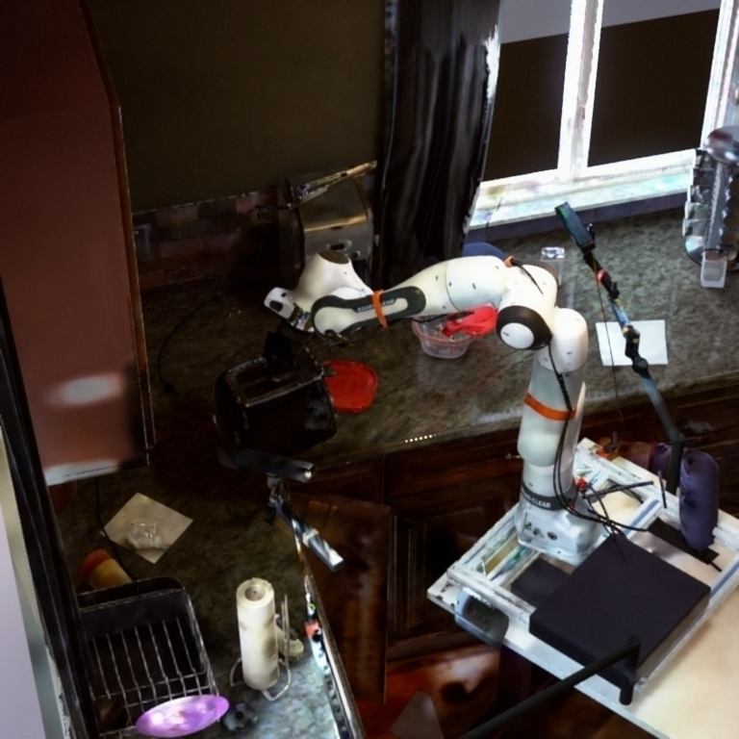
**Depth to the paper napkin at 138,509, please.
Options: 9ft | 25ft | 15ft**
15ft

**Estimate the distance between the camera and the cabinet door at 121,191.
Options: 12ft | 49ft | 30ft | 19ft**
12ft

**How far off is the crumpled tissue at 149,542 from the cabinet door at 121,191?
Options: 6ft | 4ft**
4ft

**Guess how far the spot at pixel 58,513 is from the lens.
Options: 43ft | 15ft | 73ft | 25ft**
15ft

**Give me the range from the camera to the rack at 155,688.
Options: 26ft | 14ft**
14ft

